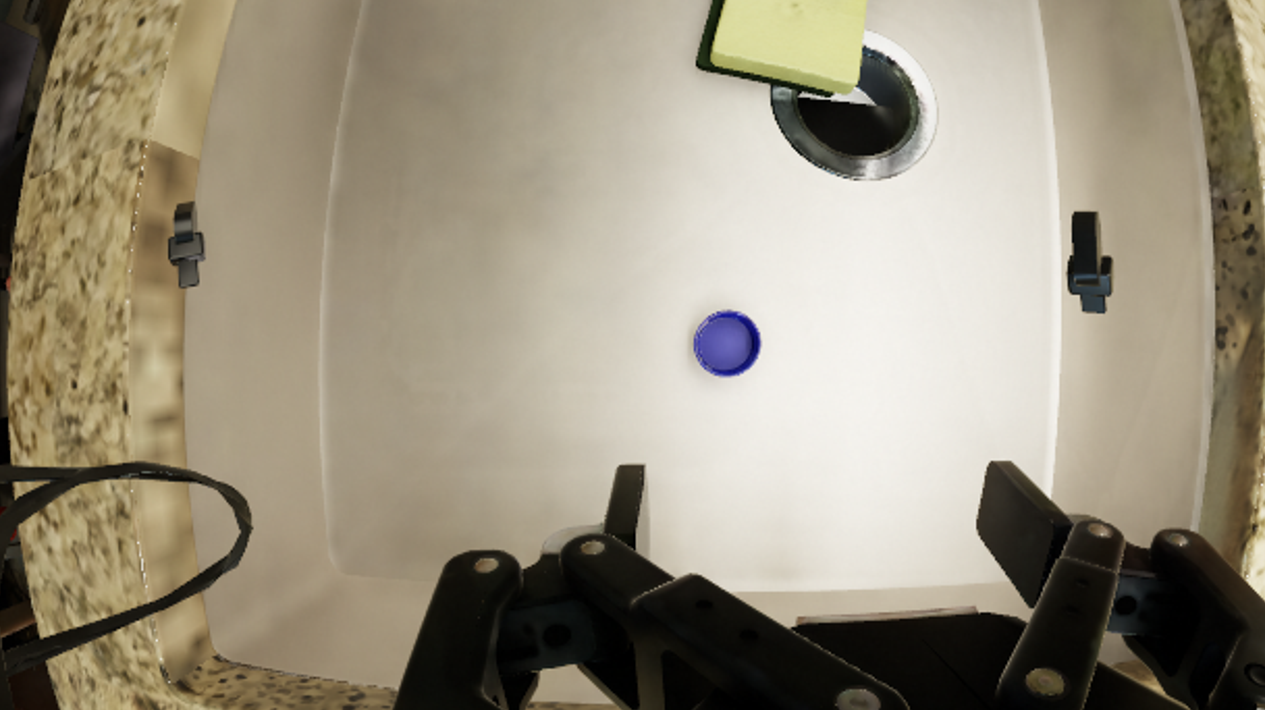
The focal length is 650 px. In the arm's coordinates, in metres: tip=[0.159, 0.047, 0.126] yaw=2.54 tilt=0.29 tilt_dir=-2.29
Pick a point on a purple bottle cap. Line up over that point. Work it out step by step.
Purple bottle cap: at (721, 343)
Spot straight below the gripper: (754, 426)
Offset right in the image: about -0.016 m
Offset up in the image: about 0.039 m
Image right, in the arm's axes = (cos(yaw), sin(yaw)) = (cos(2.54), sin(2.54)) = (-0.824, 0.566)
Image up, in the arm's axes = (-sin(yaw), cos(yaw)) = (-0.566, -0.824)
Move = offset right * image right + offset up * image up = -0.016 * (-0.824, 0.566) + 0.039 * (-0.566, -0.824) = (-0.009, -0.041) m
Target = tip + move = (0.159, 0.047) + (-0.009, -0.041) = (0.150, 0.006) m
Distance to move = sqrt((-0.009)^2 + (-0.041)^2) = 0.042 m
Already lined up (within 0.02 m)? 0.042 >= 0.02, so no
